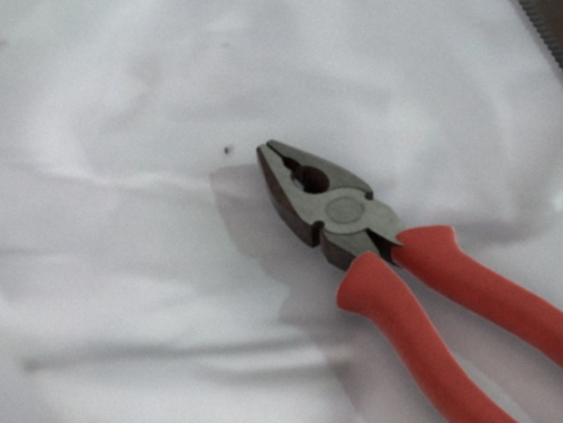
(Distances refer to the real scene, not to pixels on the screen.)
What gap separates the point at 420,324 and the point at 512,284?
0.037m

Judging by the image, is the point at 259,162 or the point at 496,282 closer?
the point at 496,282

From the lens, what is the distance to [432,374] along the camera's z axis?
0.537m

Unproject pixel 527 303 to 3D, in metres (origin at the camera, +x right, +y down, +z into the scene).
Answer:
(0.085, 0.031, 0.556)

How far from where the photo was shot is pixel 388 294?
0.564m

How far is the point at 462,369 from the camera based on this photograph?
539 mm

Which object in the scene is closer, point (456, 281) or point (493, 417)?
point (493, 417)

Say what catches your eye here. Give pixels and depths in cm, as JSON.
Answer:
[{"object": "red handled pliers", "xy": [354, 240], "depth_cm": 58.7}]

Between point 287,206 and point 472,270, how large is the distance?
0.253 feet

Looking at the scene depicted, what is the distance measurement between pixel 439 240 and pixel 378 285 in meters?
0.031

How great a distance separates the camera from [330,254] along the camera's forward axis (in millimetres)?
591

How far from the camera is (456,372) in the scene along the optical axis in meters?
0.536

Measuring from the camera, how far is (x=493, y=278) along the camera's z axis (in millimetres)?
566

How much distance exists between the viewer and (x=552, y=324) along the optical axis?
54.8cm

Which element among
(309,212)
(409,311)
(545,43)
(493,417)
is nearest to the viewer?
(493,417)

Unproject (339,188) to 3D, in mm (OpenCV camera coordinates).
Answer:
(22, -9, 607)

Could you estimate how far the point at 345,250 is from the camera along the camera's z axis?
0.583 m

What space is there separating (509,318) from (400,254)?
49 millimetres
